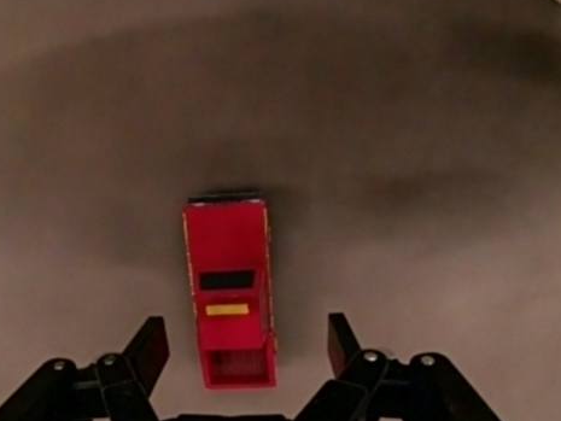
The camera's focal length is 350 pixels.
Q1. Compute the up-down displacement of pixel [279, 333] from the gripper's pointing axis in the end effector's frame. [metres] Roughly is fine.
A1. down: 0.03

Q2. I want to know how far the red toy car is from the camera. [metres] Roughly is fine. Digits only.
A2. 0.18

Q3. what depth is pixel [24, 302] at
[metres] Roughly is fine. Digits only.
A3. 0.22

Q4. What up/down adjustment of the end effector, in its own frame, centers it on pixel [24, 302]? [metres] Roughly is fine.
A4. down: 0.02

